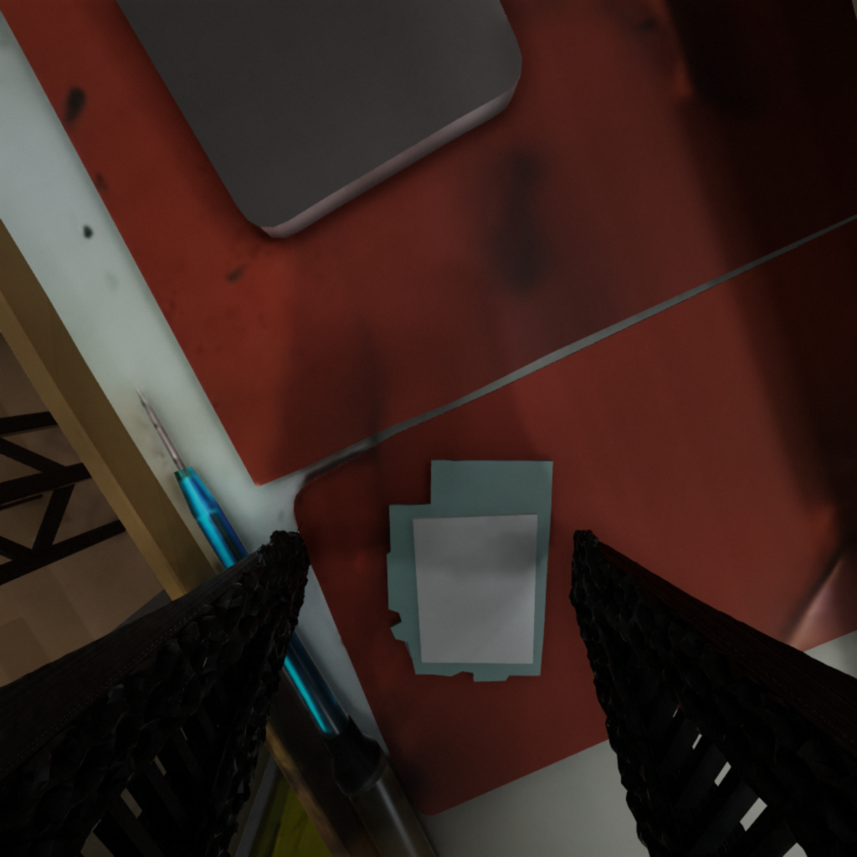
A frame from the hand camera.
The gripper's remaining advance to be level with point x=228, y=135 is 1.2 inches.
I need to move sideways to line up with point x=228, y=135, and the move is 1.9 inches left.
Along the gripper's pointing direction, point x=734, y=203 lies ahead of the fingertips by 1.5 inches.
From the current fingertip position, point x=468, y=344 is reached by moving 0.3 inches right, 2.0 inches up and 1.0 inches forward.
